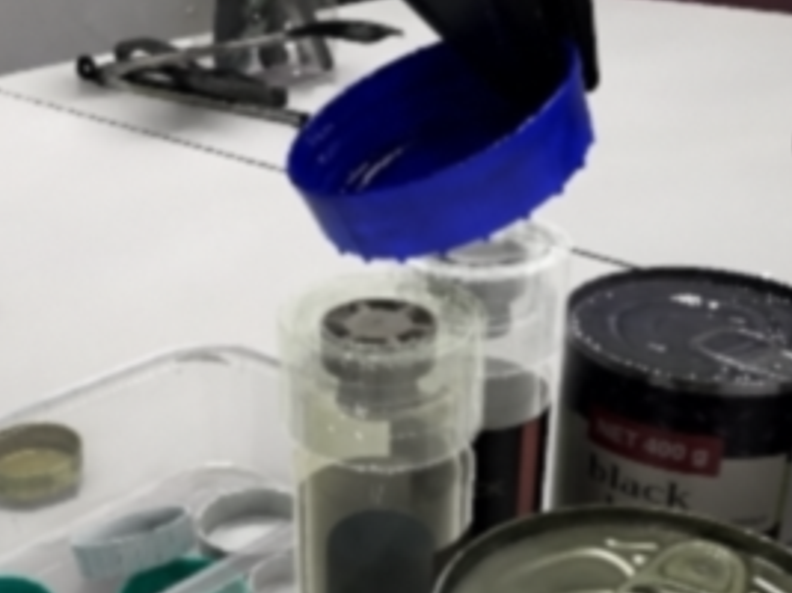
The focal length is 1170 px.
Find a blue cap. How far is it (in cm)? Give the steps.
Pixel: (434, 191)
Edge pixels: (311, 214), (581, 80)
Apparent span = sqrt((581 - 311)^2 + (214 - 80)^2) = 301 px
Actual span: about 3.8 cm
Depth = focal length * actual span / apparent span = 1170 * 3.8 / 301 = 14.8 cm
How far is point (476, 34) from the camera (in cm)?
15.8
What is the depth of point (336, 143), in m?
0.173
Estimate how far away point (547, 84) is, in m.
0.155
